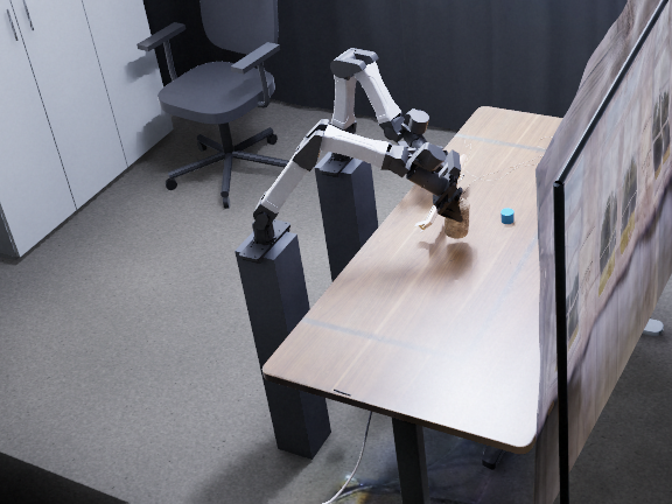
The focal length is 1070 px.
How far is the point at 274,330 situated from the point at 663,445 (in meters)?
1.361

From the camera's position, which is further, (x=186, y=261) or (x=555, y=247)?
(x=186, y=261)

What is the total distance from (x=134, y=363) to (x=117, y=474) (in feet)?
1.908

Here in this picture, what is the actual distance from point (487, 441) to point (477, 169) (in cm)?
118.8

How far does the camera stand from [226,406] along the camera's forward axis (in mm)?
3964

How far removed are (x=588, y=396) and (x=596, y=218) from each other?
55.6 cm

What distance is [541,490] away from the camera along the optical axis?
268.4 centimetres

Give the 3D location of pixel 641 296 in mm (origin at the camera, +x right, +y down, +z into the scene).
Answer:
(919, 135, 3192)

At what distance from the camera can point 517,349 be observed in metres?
2.739

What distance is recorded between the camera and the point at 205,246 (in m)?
4.822

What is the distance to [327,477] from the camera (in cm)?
362.1

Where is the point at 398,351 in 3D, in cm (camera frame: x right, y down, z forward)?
(16.3, 26.1, 278.8)

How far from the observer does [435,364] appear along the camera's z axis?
2.730 metres

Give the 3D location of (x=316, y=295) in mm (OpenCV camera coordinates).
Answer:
(-80, 182, 4436)

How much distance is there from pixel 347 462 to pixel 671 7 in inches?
71.25

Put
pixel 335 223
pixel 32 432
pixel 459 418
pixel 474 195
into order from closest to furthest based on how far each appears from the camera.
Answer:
1. pixel 459 418
2. pixel 474 195
3. pixel 335 223
4. pixel 32 432

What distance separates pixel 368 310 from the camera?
2.939 m

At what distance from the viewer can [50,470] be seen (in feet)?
12.498

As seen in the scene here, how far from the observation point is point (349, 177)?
11.623 ft

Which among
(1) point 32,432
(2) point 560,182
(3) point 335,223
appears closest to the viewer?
(2) point 560,182

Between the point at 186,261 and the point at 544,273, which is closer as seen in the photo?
the point at 544,273

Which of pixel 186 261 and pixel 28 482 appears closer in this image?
pixel 28 482

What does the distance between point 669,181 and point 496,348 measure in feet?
3.081
